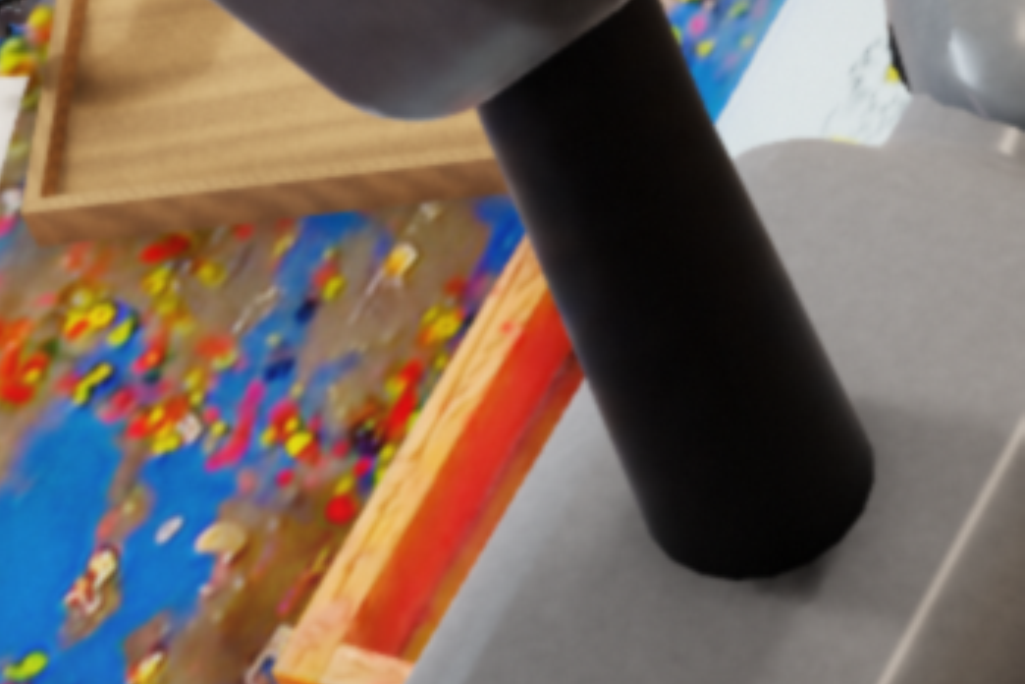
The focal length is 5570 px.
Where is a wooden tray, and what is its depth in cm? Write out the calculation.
Pixel: (192, 204)
Opposite edges: (44, 221), (494, 169)
Apparent size = sqrt((494 - 44)^2 + (221 - 169)^2) = 453 px
Actual size: about 21.2 cm
Distance = focal length * actual size / apparent size = 5570 * 21.2 / 453 = 260.7 cm
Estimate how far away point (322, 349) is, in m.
2.455
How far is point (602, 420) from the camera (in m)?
1.763
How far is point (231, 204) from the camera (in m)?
2.510
